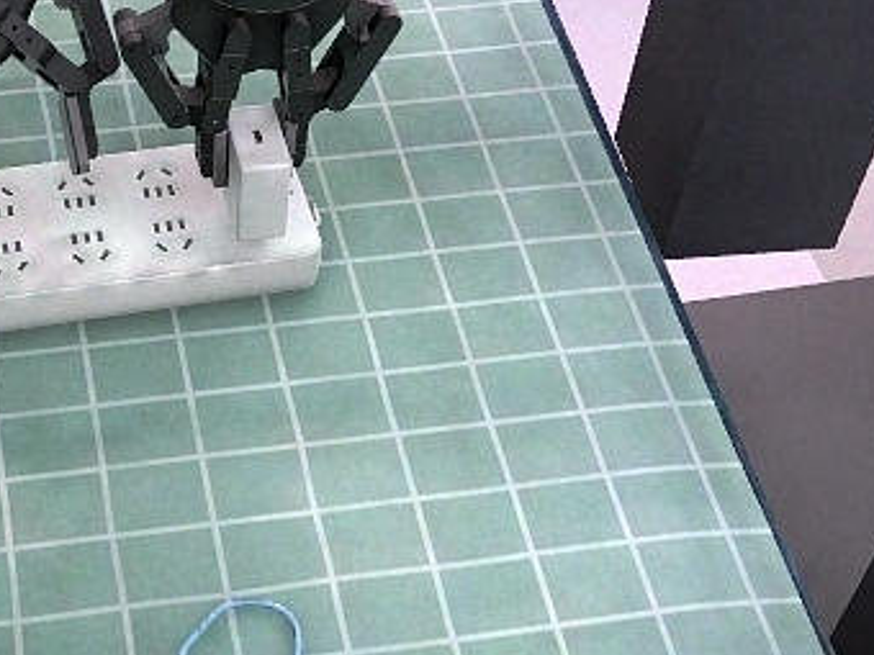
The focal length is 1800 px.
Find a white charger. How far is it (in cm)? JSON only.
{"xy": [255, 219], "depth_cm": 86.8}
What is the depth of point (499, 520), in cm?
83.3
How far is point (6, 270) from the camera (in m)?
0.885
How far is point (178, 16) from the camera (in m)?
0.796
